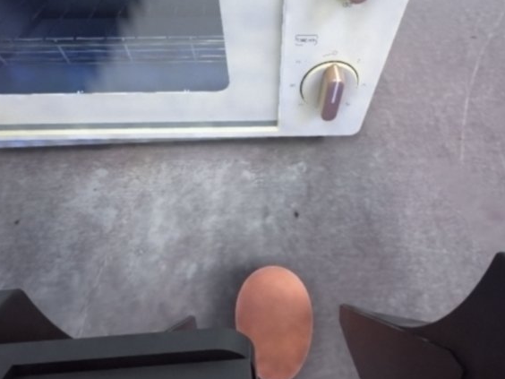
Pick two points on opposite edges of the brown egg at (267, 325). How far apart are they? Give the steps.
Physical size: about 3.9 cm
Edge pixels: (236, 325), (312, 325)
Apparent size = 312 - 236 = 76 px
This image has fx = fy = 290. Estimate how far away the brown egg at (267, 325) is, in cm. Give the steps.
Depth = focal length * physical size / apparent size = 290 * 3.9 / 76 = 14.9 cm
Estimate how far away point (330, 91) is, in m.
0.174
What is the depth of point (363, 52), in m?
0.171
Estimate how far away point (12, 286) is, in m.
0.191
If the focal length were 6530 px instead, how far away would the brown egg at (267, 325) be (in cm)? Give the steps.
Depth = focal length * physical size / apparent size = 6530 * 3.9 / 76 = 335.1 cm
